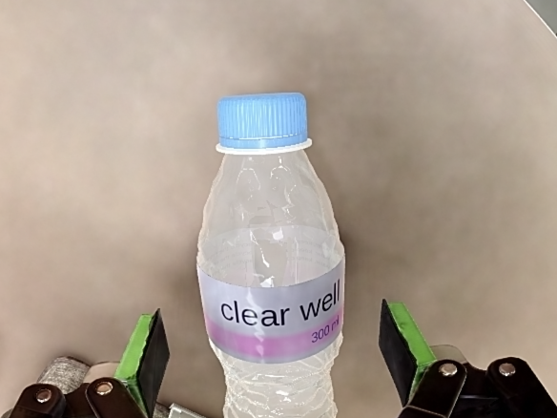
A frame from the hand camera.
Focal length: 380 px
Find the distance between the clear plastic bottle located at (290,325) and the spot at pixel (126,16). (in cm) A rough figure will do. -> approx. 13 centimeters
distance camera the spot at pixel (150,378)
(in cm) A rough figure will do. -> approx. 12 centimeters
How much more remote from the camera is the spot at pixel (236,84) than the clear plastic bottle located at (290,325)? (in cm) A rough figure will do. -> approx. 2 centimeters
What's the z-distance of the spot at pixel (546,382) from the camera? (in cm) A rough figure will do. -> approx. 23 centimeters
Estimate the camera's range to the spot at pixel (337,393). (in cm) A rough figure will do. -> approx. 21 centimeters
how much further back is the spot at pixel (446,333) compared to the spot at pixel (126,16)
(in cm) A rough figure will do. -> approx. 7 centimeters
